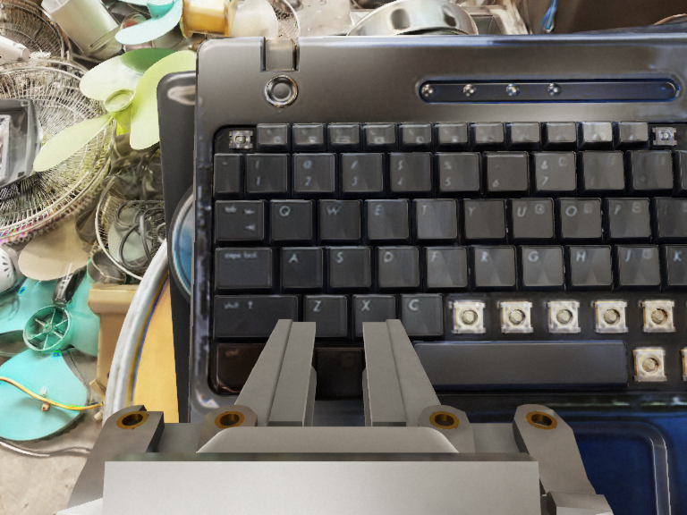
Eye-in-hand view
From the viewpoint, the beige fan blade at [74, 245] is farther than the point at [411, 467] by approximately 82 cm.
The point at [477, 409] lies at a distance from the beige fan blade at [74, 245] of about 85 cm.
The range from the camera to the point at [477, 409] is 18 cm.
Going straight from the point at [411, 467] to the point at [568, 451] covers 8 cm.
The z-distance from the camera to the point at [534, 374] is 18 cm.
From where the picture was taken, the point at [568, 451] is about 9 cm away.
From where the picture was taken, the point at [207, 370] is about 18 cm away.
